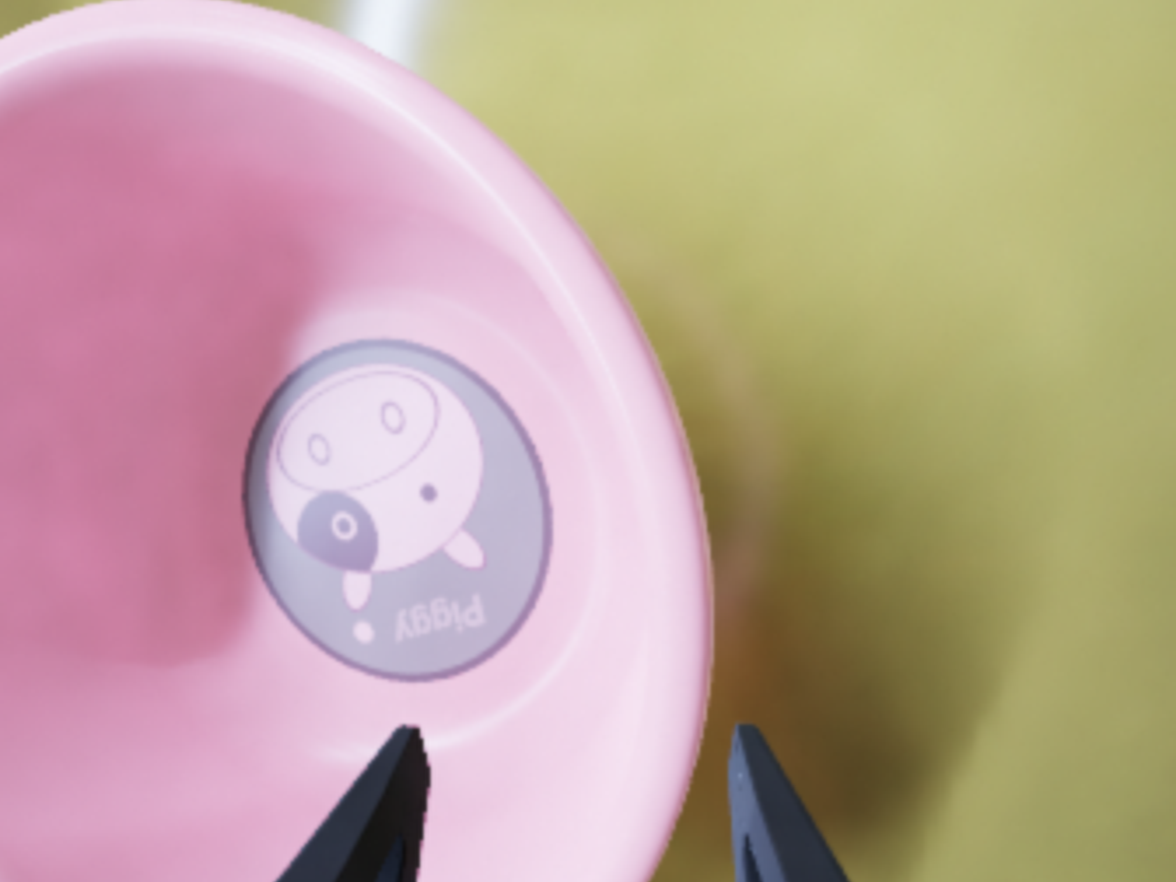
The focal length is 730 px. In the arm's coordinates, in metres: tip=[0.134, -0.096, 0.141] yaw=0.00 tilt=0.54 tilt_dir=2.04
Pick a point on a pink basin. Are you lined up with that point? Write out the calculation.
Pink basin: at (64, 505)
Where the gripper would land: (659, 618)
Error right in the image ≈ -0.282 m
Error up in the image ≈ 0.001 m
Image right, in the arm's axes = (cos(yaw), sin(yaw)) = (cos(0.00), sin(0.00)) = (1.000, 0.000)
Image up, in the arm's axes = (-sin(yaw), cos(yaw)) = (0.000, 1.000)
Move = error right × image right + error up × image up = -0.282 × (1.000, 0.000) + 0.001 × (0.000, 1.000) = (-0.282, 0.001) m
Goal = tip + move = (0.134, -0.096) + (-0.282, 0.001) = (-0.148, -0.095) m
Distance to move = √((-0.282)² + 0.001²) = 0.282 m
Lined up (within 0.02 m)? 0.282 ≥ 0.02, so no
